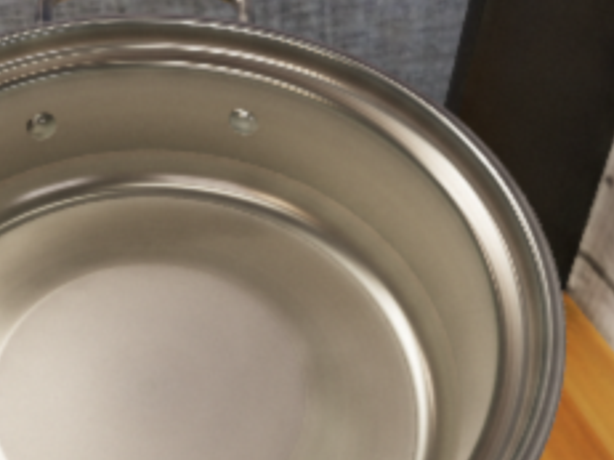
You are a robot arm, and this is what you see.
Operator: The point at (x=259, y=280) and the metal pot at (x=203, y=437): distance?
Robot: 30 mm
Operator: From the camera, how far is the metal pot at (x=203, y=437)?
Robot: 123 mm
Operator: Can you tell if the point at (x=572, y=429) is closer to the camera than the point at (x=54, y=408)? Write 1 for yes and 0 for no.
Robot: 0
